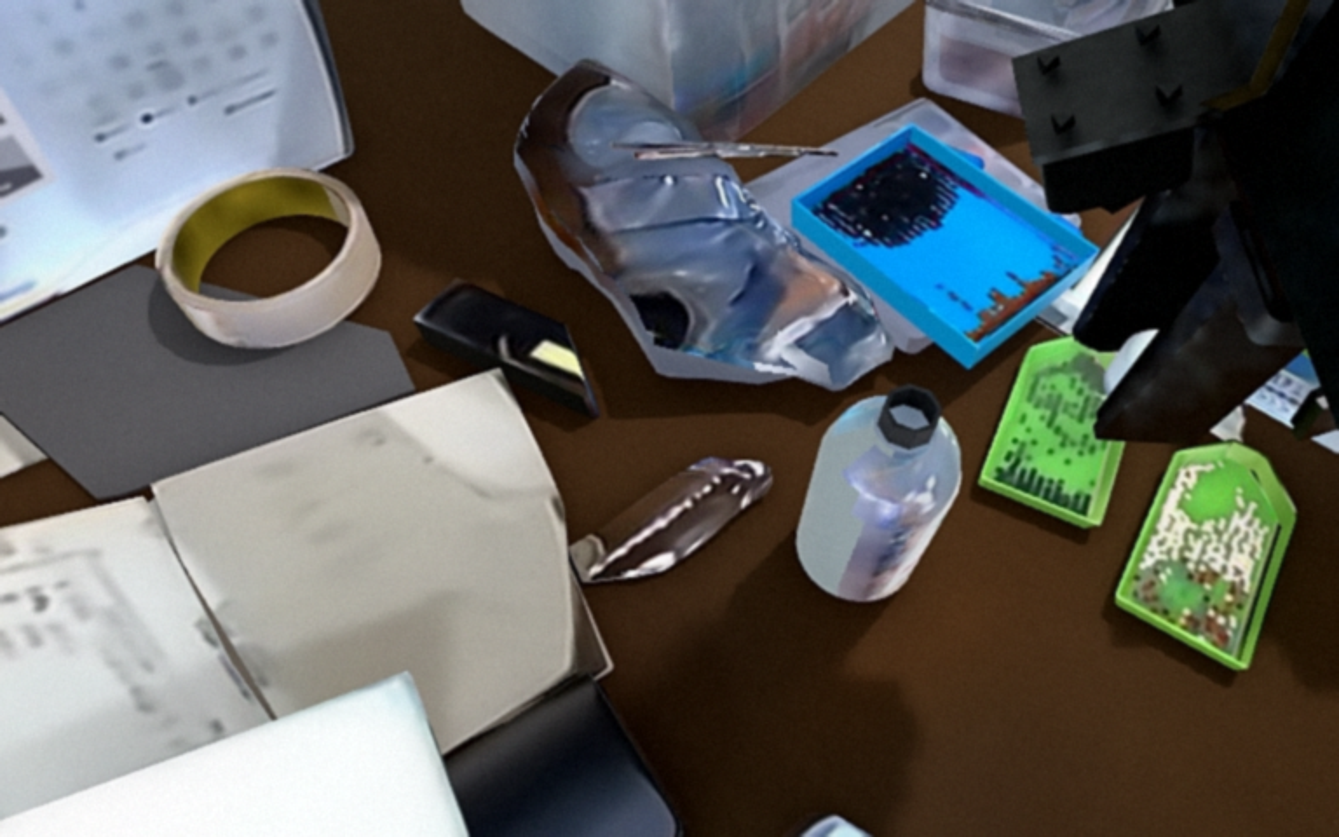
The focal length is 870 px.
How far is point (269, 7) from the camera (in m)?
0.389
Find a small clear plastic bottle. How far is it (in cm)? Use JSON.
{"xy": [884, 455], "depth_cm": 26.1}
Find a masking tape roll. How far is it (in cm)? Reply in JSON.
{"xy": [283, 183], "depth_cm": 42.2}
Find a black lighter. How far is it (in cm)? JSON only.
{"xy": [480, 333], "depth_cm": 37.7}
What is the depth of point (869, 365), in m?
0.369
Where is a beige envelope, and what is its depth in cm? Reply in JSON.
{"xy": [394, 569], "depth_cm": 32.5}
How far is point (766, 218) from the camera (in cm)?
37.1
